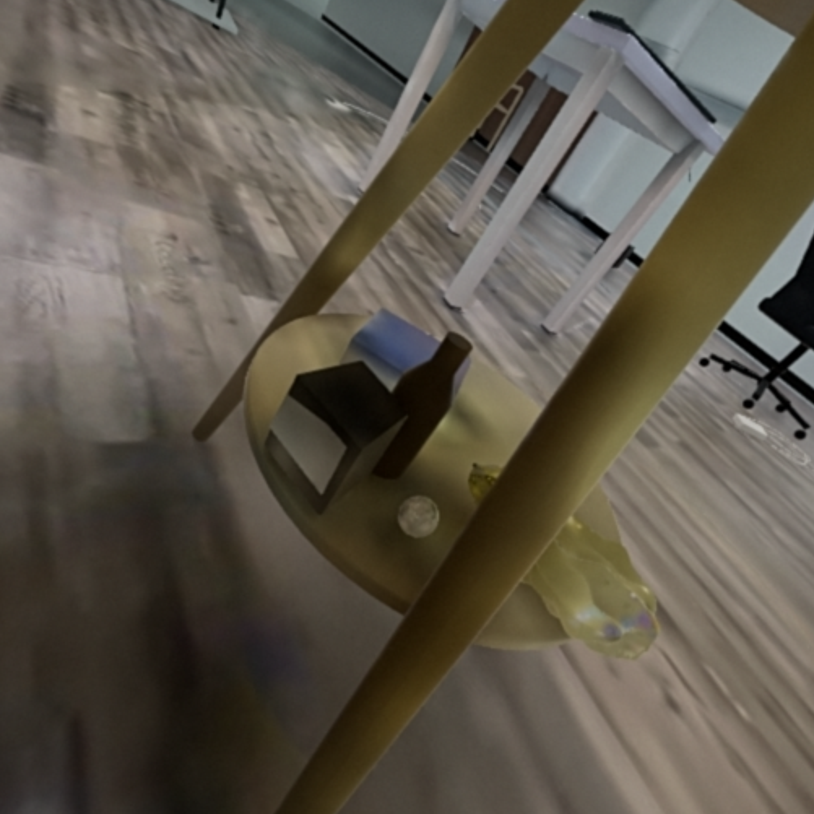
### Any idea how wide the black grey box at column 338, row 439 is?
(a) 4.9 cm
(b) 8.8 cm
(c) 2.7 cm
b

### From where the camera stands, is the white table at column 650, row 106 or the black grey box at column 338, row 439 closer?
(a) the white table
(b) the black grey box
b

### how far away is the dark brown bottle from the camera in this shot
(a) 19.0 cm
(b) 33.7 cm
b

